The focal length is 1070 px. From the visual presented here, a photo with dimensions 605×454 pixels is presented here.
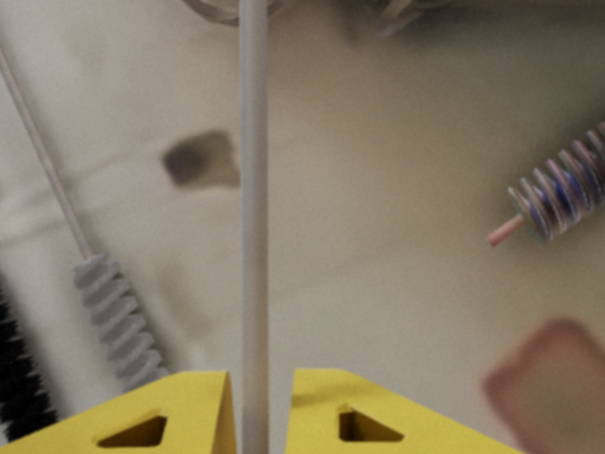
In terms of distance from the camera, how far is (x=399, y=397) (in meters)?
0.082

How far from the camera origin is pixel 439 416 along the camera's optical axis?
7.9 centimetres

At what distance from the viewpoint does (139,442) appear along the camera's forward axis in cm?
8.0

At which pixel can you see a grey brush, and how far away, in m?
(135,363), 0.189 m

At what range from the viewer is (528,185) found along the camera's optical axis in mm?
183

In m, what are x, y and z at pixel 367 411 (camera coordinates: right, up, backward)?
(0.005, -0.014, -0.080)

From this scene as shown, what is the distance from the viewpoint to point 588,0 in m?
0.177

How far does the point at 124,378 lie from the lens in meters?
0.192

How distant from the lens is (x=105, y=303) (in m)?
0.186

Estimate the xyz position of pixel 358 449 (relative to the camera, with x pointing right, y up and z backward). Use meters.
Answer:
(0.004, -0.015, -0.074)

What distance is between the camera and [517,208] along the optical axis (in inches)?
7.29
